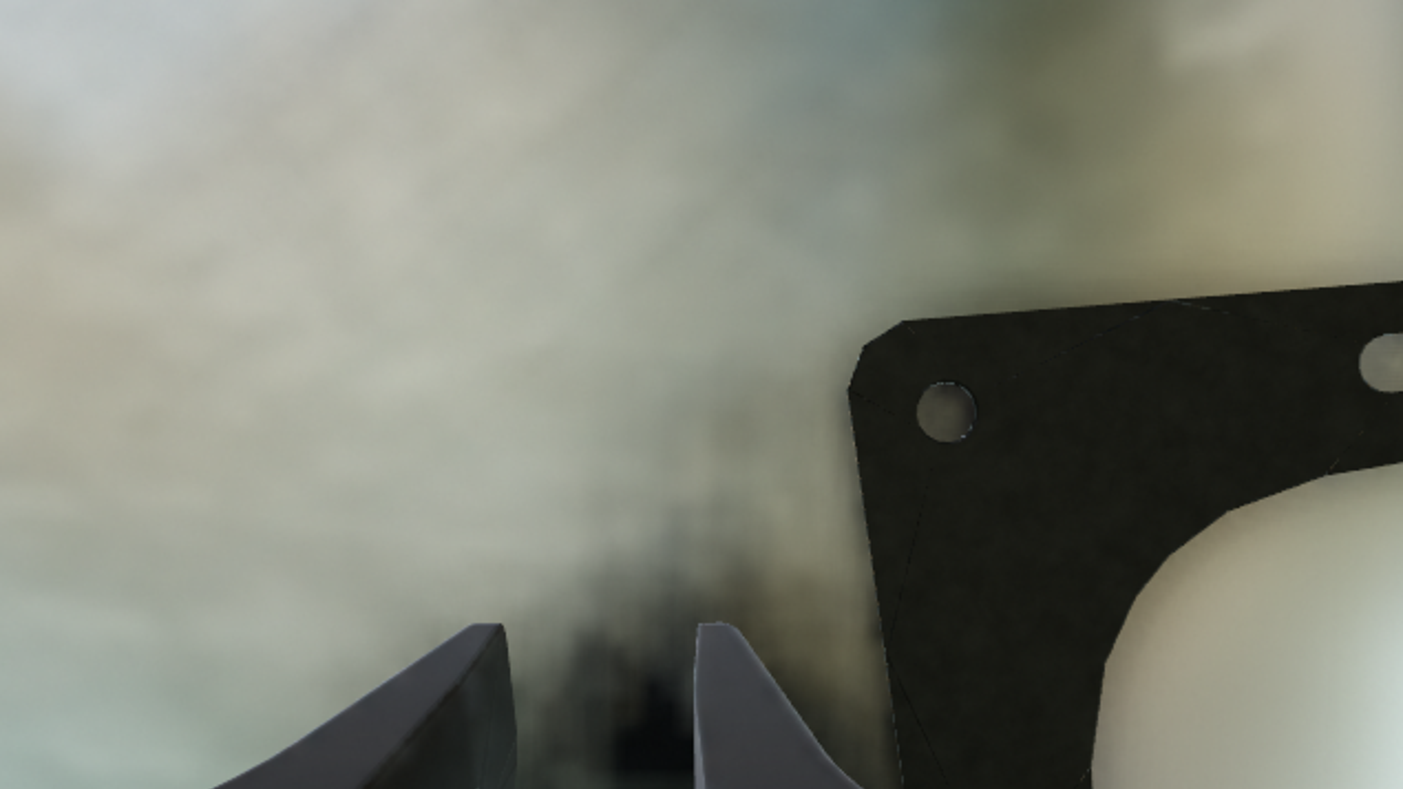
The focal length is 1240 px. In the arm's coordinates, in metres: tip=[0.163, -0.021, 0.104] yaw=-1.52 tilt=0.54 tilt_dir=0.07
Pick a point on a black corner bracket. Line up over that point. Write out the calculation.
Black corner bracket: pixel (986, 644)
Where the gripper would land: (635, 649)
Error right in the picture ≈ 0.038 m
Error up in the picture ≈ 0.001 m
Picture right, in the arm's axes = (cos(yaw), sin(yaw)) = (cos(-1.52), sin(-1.52)) = (0.051, -0.999)
Picture up, in the arm's axes = (-sin(yaw), cos(yaw)) = (0.999, 0.051)
Move = error right × picture right + error up × picture up = 0.038 × (0.051, -0.999) + 0.001 × (0.999, 0.051) = (0.003, -0.038) m
New position = tip + move = (0.163, -0.021) + (0.003, -0.038) = (0.166, -0.059) m
Distance to move = √(0.003² + (-0.038)²) = 0.038 m
Lined up already (within 0.02 m)? 0.038 ≥ 0.02, so no
